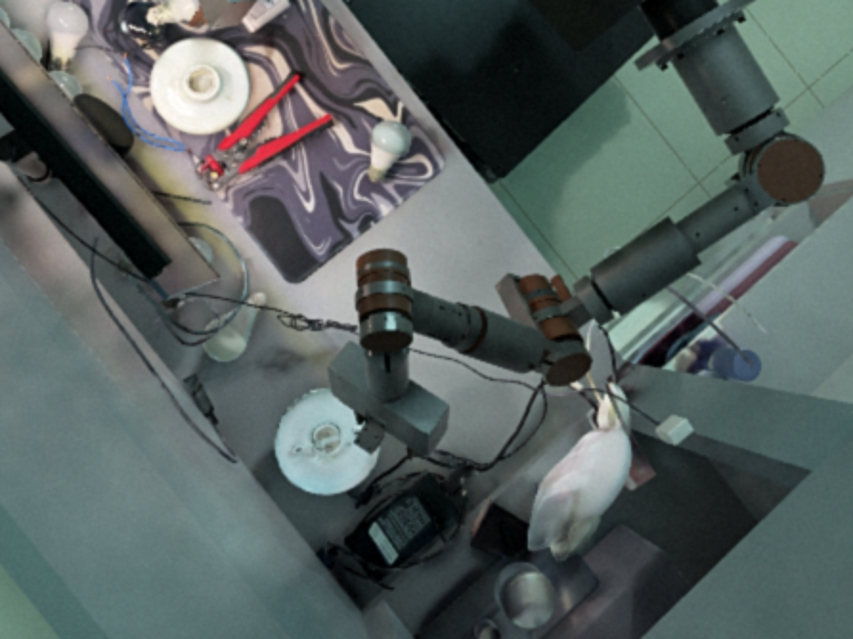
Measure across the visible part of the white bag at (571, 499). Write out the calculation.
Real size ≈ 18.4 cm
Edges: (541, 548), (617, 428)
Size in pixels = √((617 − 541)² + (548 − 428)²) = 142 px
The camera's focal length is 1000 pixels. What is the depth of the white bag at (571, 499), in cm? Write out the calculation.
Distance = focal length × real size / size in pixels = 1000 × 18.4 / 142 = 129.6 cm
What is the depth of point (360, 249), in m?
1.466
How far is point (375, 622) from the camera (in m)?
1.321
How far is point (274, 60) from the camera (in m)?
1.475
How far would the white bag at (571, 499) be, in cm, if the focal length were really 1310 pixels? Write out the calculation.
Distance = focal length × real size / size in pixels = 1310 × 18.4 / 142 = 169.7 cm
